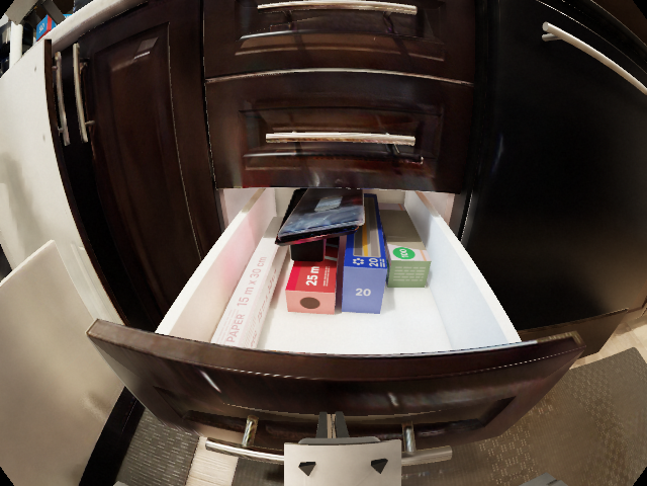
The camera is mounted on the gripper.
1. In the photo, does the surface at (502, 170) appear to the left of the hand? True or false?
False.
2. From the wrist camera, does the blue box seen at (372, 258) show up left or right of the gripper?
Right.
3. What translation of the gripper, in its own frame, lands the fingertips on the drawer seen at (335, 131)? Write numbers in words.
One centimetre to the right / twenty-nine centimetres up / nineteen centimetres forward.
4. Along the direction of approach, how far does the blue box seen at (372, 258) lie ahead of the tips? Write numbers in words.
Twenty-one centimetres.
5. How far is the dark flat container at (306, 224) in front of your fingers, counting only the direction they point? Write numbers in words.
Twenty-four centimetres.
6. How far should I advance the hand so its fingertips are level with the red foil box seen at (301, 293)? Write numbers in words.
Twenty-two centimetres.
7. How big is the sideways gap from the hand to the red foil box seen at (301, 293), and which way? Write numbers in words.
Three centimetres to the left.
